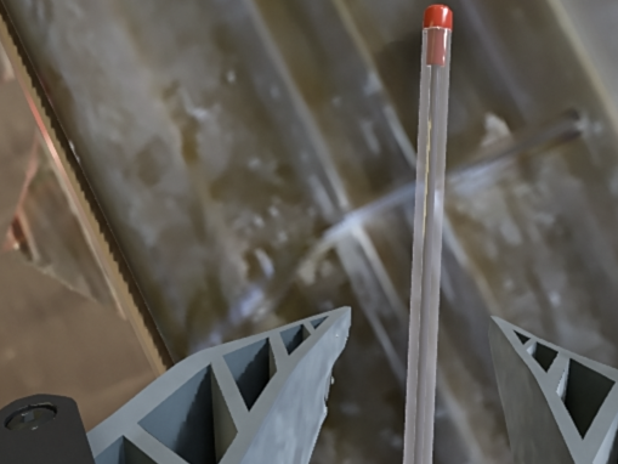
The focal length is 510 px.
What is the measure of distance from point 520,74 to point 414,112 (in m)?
0.028

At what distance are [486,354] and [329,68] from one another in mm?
83

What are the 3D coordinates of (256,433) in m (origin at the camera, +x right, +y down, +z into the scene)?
(-0.005, 0.023, 0.066)

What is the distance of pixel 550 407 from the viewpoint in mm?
66

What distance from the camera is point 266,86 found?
0.438 ft

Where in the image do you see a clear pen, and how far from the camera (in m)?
[417,462], 0.126 m

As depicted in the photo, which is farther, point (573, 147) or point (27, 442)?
point (573, 147)

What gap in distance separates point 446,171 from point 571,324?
49mm

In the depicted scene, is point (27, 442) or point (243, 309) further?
point (243, 309)

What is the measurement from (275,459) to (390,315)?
0.064 meters

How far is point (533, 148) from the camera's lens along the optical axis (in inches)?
4.67

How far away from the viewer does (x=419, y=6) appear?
4.81 inches

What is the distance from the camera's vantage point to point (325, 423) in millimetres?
140

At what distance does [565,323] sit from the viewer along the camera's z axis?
12.2 centimetres

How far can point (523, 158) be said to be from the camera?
0.393 ft

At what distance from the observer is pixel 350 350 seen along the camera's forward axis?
13.6 cm

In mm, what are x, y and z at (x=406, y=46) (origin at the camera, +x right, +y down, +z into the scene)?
(25, -47, 124)

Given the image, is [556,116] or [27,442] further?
[556,116]
